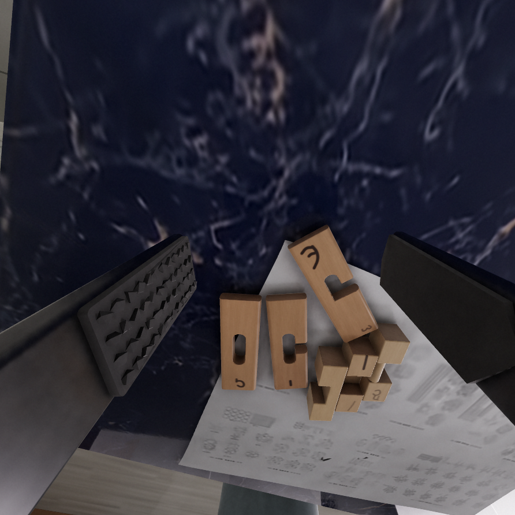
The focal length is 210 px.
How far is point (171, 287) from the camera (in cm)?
7.3
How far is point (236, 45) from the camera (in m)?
0.10
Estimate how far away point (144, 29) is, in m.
0.10
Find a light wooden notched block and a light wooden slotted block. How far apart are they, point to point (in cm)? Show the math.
Light wooden notched block: pixel (346, 310), depth: about 15.2 cm
Light wooden slotted block: pixel (245, 321), depth: about 15.3 cm
Offset in the image plane: about 7.3 cm
Depth offset = 15.3 - 15.2 = 0.1 cm
Distance = sqrt(offset in the image plane^2 + depth offset^2) = sqrt(7.3^2 + 0.1^2) = 7.3 cm
